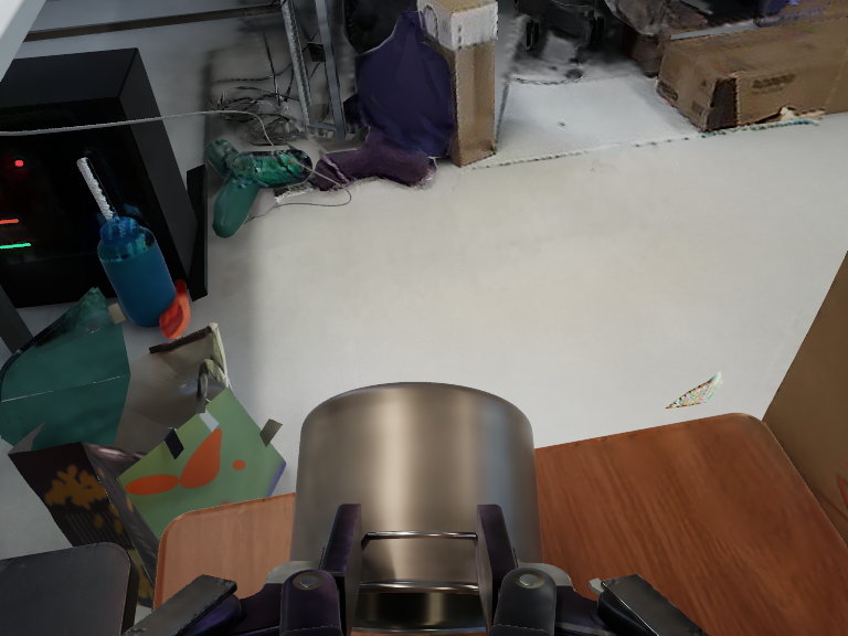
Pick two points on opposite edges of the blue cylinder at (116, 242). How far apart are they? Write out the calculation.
Actual size ≈ 11.2 cm
Edges: (97, 252), (147, 229)
Size in pixels = √((147 − 97)² + (252 − 229)²) = 55 px
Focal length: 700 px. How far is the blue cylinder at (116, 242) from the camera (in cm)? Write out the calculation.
Distance from the camera = focal length × actual size ÷ size in pixels = 700 × 11.2 ÷ 55 = 142.5 cm
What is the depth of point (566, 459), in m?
0.396
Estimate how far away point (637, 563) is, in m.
0.351
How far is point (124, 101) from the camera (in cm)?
137.9
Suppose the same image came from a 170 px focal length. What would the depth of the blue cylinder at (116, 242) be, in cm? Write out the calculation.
Distance from the camera = focal length × actual size ÷ size in pixels = 170 × 11.2 ÷ 55 = 34.6 cm
